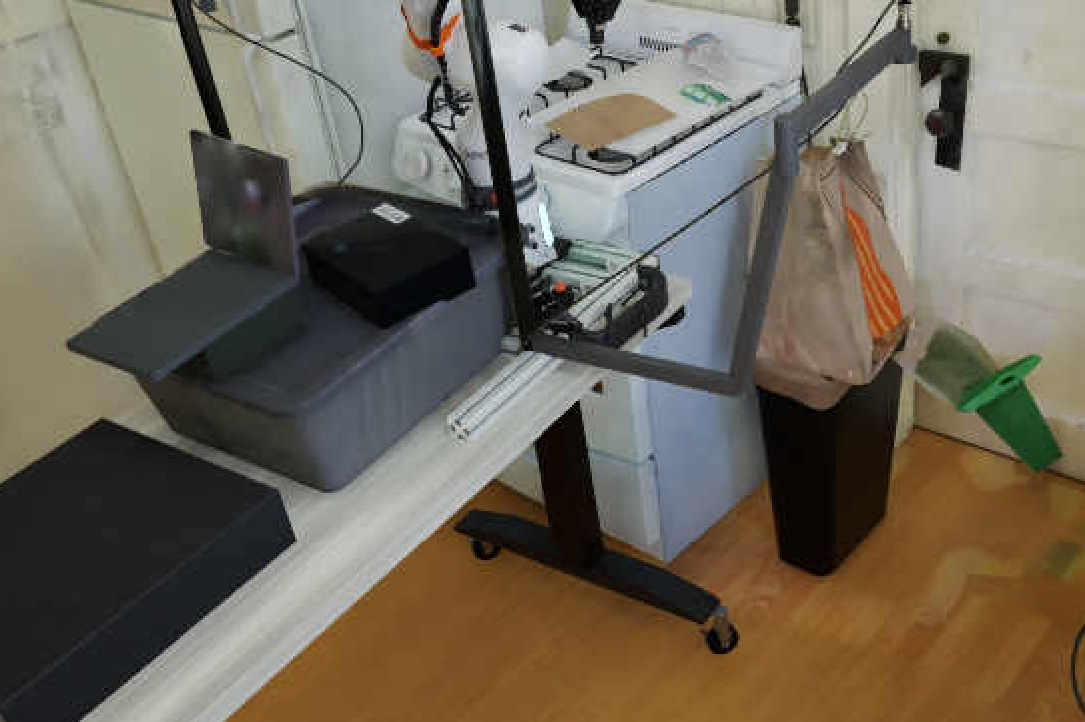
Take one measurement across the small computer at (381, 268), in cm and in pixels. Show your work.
Actual size ≈ 18.3 cm
Endpoints: (331, 293), (447, 237)
Size in the image = √((447 - 331)² + (293 - 237)²) = 129 px
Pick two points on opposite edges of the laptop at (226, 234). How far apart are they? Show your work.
Actual size ≈ 33.3 cm
Endpoints: (143, 378), (275, 153)
Size in the image = √((275 - 143)² + (378 - 153)²) = 261 px
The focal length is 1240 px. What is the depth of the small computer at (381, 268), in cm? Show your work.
Distance = focal length · actual size / size in the image = 1240 · 18.3 / 129 = 175.9 cm
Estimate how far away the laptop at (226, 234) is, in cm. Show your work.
Distance = focal length · actual size / size in the image = 1240 · 33.3 / 261 = 158.2 cm
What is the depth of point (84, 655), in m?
1.36
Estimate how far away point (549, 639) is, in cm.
258.9
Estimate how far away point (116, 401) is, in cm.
315.0
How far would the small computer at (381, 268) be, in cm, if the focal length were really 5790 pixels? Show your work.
Distance = focal length · actual size / size in the image = 5790 · 18.3 / 129 = 821.4 cm
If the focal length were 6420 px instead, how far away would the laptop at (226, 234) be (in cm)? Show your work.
Distance = focal length · actual size / size in the image = 6420 · 33.3 / 261 = 819.1 cm
